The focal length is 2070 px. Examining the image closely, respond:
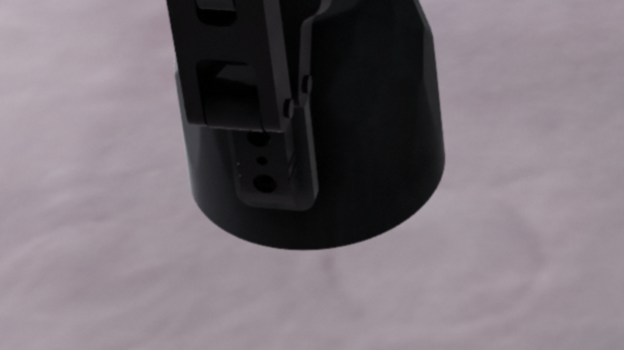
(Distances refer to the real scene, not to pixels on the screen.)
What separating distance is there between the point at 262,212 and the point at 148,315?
0.134 metres

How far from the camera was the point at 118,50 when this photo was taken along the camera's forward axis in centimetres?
81.3

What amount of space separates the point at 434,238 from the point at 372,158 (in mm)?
155

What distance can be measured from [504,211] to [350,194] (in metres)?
0.164

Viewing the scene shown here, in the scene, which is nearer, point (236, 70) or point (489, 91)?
point (236, 70)

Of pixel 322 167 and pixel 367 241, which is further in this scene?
pixel 367 241

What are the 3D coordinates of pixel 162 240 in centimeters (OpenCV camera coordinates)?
(-5.2, 2.3, 72.4)

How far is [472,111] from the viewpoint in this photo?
0.765m

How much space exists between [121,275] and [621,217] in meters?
0.174

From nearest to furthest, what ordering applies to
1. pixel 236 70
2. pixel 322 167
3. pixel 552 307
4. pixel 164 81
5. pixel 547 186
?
1. pixel 236 70
2. pixel 322 167
3. pixel 552 307
4. pixel 547 186
5. pixel 164 81

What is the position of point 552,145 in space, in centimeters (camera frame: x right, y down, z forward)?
(8.7, -1.1, 74.7)

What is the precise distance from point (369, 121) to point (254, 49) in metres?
0.069

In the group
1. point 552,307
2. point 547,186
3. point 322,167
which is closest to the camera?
point 322,167

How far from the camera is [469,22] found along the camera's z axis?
0.807 metres

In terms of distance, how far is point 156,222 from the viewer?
73.2 cm

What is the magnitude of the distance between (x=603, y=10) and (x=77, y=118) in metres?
0.208

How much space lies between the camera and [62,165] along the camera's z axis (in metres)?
0.761

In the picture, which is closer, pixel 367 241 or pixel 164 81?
pixel 367 241

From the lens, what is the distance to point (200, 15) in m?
0.493

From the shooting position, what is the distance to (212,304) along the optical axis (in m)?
0.696

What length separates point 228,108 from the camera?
511mm

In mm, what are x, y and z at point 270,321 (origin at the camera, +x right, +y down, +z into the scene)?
(-14, 49, 687)

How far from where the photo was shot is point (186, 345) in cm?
68.2
